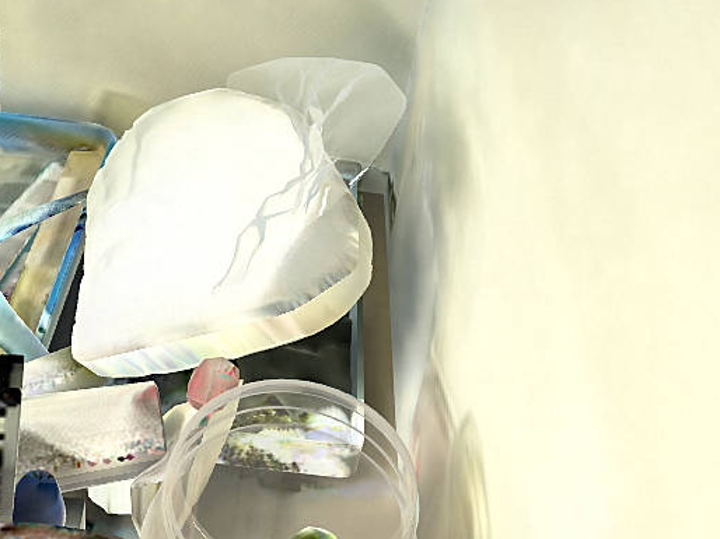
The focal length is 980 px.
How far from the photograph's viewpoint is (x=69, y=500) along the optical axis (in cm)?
25.4

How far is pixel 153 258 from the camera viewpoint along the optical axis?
27.8 centimetres

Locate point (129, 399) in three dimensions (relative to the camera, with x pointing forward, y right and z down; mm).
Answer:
(240, -57, 32)

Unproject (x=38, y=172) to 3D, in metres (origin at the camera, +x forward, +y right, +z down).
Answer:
(0.381, -0.129, -0.039)

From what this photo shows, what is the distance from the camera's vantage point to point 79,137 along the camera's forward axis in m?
0.39

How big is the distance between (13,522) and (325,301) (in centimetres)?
11.7

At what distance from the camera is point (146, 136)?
1.045ft

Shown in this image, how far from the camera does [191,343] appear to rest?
26.0 cm

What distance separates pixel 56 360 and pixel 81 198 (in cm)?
8.5

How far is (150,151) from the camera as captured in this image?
31.4cm

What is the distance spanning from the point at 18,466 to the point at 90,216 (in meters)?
0.11

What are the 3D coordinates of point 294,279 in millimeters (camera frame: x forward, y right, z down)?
(260, -18, 2)

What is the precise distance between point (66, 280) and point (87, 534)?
0.554 feet

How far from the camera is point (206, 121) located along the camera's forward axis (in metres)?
0.31

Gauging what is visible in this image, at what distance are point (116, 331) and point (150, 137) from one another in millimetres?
83

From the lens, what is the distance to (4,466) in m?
0.14

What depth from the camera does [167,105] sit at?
0.32m
